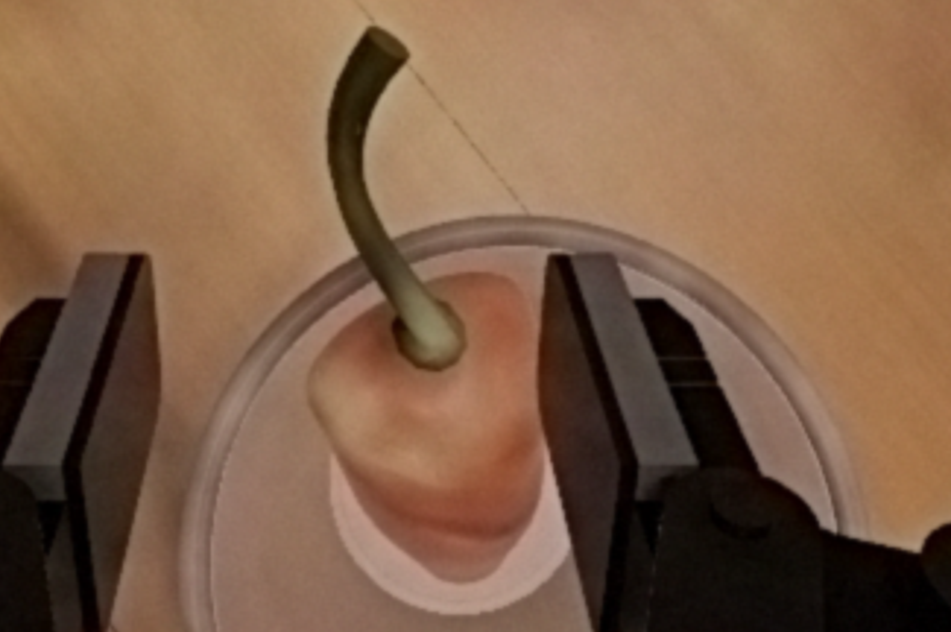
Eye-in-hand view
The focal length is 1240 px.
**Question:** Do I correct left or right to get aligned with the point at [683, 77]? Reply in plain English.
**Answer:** To grasp the point at [683, 77], the jaws have to slide right.

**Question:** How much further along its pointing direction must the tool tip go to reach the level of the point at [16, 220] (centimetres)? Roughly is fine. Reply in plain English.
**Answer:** Depth-wise, along the approach, the point at [16, 220] lies in front of the fingers by 17 centimetres.

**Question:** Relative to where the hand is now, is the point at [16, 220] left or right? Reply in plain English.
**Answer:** To grasp the point at [16, 220], the jaws have to slide left.

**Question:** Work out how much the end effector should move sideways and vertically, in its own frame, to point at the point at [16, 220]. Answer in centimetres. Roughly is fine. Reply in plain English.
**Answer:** Aligning the claw with the point at [16, 220] in the gripper frame takes 9 centimetres to the left and 8 centimetres down.

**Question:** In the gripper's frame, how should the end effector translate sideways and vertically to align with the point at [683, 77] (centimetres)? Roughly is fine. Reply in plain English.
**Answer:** In the tool frame, pointing the fingers straight at the point at [683, 77] calls for a shift of 9 centimetres to the right and 5 centimetres down.

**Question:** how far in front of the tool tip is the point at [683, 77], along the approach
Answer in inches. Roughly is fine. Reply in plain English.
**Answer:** The approach depth from the fingertips to the point at [683, 77] is about 8 inches.

